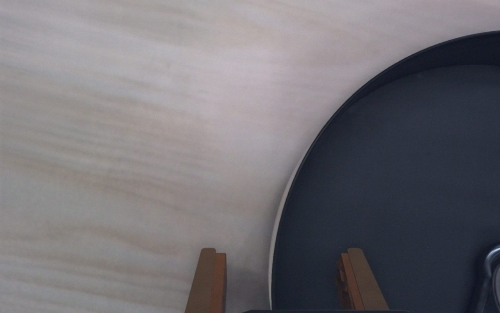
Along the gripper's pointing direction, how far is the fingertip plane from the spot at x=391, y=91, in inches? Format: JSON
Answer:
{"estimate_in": 2.1}
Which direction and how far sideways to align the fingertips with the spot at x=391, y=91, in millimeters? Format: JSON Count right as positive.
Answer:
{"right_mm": 43}
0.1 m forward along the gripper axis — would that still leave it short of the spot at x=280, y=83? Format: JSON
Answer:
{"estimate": false}
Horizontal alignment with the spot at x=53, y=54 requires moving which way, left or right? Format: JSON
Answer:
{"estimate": "left"}
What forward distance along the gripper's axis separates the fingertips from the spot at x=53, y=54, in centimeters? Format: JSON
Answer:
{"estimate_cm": 6.3}
